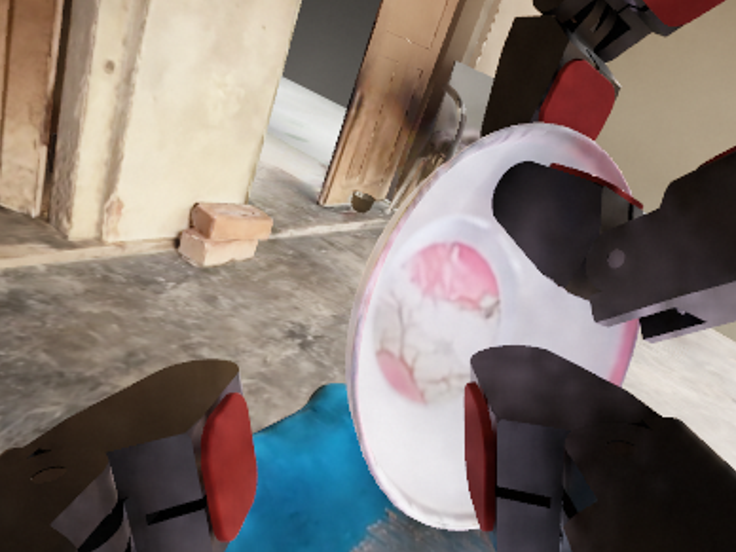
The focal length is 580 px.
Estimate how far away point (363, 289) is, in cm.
18.1
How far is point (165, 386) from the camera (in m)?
0.157
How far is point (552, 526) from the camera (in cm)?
13.2
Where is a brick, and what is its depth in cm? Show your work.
Pixel: (236, 215)
Edges: (191, 219), (273, 223)
Apparent size = √((273 − 191)² + (223 − 219)²) = 82 px
Actual size ≈ 24.8 cm
Depth = focal length × actual size ÷ apparent size = 580 × 24.8 ÷ 82 = 175.4 cm
